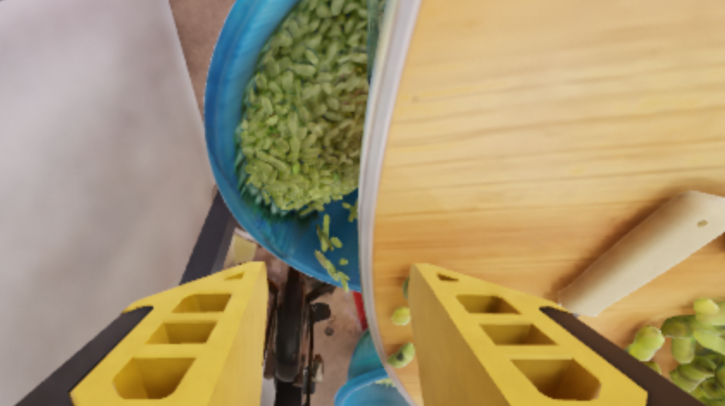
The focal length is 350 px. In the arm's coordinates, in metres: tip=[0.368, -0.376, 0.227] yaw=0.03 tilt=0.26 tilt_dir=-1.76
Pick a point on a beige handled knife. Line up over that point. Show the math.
Beige handled knife: at (627, 274)
Where the gripper would land: (344, 8)
Offset right in the picture ~ 0.127 m
Offset up in the picture ~ -0.039 m
Picture right, in the arm's axes = (cos(yaw), sin(yaw)) = (cos(0.03), sin(0.03)) = (1.000, 0.030)
Picture up, in the arm's axes = (-sin(yaw), cos(yaw)) = (-0.030, 1.000)
Move = offset right * picture right + offset up * picture up = 0.127 * (1.000, 0.030) + (-0.039) * (-0.030, 1.000) = (0.128, -0.035) m
New position = tip + move = (0.368, -0.376) + (0.128, -0.035) = (0.496, -0.411) m
Length of the move = sqrt(0.128**2 + (-0.035)**2) = 0.133 m
Lined up before the move (within 0.02 m)? 0.133 >= 0.02, so no
